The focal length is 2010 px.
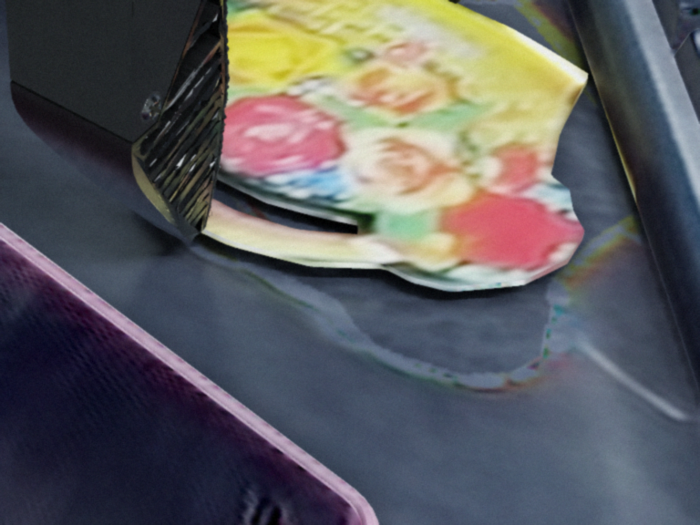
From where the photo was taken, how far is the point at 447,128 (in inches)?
16.00

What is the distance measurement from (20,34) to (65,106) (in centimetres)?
1.4

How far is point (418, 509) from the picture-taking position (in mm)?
344

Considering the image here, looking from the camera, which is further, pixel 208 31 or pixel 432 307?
pixel 432 307

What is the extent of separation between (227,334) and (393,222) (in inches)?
1.56

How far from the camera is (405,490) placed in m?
0.35

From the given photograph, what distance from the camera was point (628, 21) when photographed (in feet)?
1.36

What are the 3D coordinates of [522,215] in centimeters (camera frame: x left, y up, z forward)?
(-3.3, 0.9, 38.7)

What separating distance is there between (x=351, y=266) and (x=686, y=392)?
6.6 centimetres

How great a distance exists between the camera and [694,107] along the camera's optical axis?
39.5cm

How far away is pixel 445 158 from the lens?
1.310 ft

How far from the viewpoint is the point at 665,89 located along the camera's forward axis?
1.312 feet

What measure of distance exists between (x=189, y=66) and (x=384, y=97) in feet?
0.28

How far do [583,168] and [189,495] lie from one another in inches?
4.81

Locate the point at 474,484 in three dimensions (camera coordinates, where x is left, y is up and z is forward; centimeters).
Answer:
(-2.2, -3.8, 34.8)

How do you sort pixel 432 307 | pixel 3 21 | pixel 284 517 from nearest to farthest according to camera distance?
pixel 284 517, pixel 432 307, pixel 3 21

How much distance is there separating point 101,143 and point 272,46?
0.10 m

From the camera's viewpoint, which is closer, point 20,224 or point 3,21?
point 20,224

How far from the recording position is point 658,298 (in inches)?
14.97

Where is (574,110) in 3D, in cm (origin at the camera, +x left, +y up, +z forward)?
(-4.7, 3.2, 41.7)

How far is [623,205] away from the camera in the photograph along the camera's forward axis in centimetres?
39.8

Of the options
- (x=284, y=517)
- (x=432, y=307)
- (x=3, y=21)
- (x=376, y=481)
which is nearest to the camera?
(x=284, y=517)

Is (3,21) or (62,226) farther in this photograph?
(3,21)
